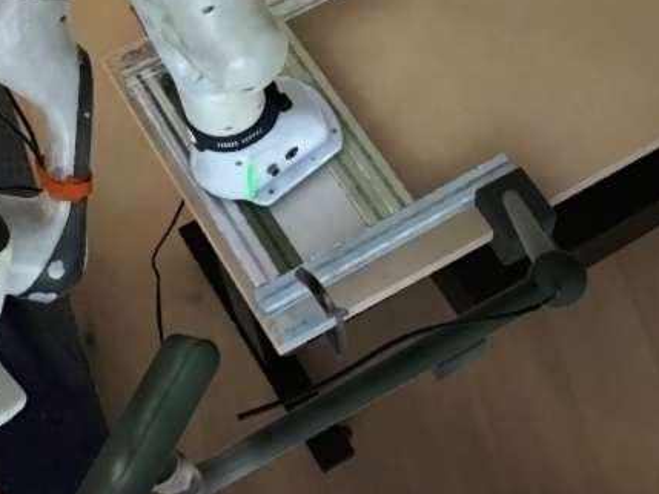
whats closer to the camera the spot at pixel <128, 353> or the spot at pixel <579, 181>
the spot at pixel <579, 181>
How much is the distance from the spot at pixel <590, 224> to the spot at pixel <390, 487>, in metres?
0.63 m
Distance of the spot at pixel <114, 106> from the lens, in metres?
2.52 m
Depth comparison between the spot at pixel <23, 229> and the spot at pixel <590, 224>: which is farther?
the spot at pixel <590, 224>
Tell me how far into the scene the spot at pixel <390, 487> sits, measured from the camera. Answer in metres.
2.09 m
